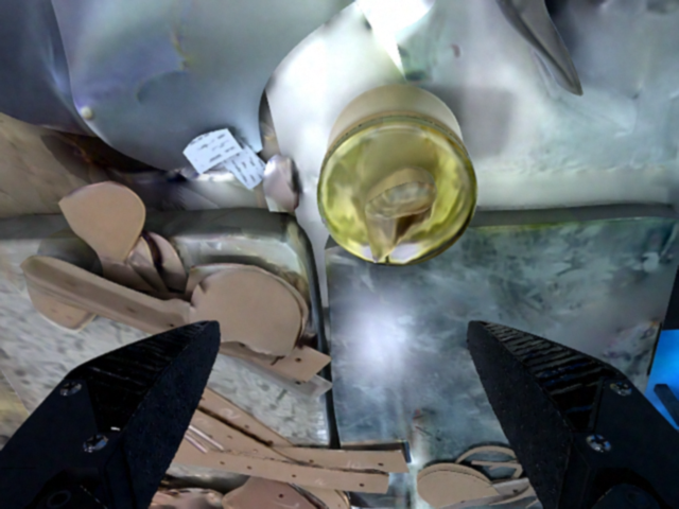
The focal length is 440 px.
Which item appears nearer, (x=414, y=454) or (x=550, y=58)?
(x=550, y=58)

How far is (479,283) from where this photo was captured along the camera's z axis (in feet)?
1.039

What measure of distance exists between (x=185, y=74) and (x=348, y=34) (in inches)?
4.05

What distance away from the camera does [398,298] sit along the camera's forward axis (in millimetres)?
328

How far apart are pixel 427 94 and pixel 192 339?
0.646 ft

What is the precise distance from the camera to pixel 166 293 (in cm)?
32.0

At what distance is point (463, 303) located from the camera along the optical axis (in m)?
0.327

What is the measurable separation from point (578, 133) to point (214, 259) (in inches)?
10.12

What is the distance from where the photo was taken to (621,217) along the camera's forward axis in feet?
0.930

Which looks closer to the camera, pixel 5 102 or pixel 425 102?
pixel 425 102

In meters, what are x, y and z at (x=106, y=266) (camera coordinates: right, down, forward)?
(-0.165, 0.009, 0.316)

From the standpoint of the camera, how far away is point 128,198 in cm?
28.9

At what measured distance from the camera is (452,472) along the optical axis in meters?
0.416

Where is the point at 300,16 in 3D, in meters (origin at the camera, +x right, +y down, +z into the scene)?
(-0.022, -0.135, 0.252)

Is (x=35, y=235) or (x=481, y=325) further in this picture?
(x=35, y=235)

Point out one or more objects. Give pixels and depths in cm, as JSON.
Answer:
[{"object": "hammer", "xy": [522, 14], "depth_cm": 22.6}, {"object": "jar lid", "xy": [415, 168], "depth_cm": 21.0}, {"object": "small paper labels", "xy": [246, 160], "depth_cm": 31.5}]

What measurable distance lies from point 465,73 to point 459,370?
0.225 meters

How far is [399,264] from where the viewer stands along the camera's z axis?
25.4cm
